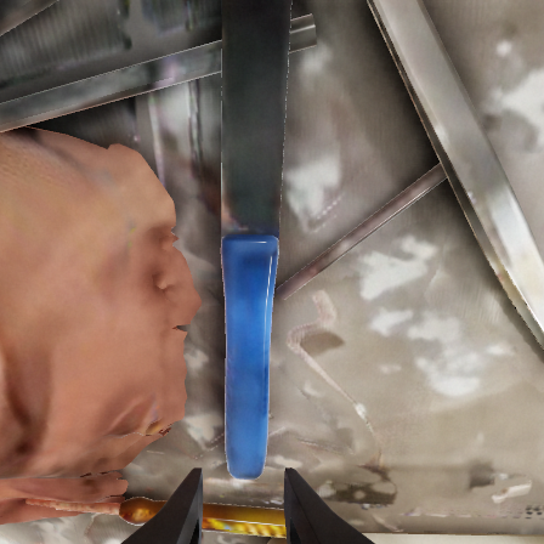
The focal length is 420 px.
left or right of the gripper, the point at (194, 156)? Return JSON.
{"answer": "left"}
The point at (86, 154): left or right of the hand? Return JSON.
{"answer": "left"}
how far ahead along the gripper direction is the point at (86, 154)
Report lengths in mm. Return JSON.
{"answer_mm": 7}
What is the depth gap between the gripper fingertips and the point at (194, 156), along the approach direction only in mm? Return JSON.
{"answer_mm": 9}
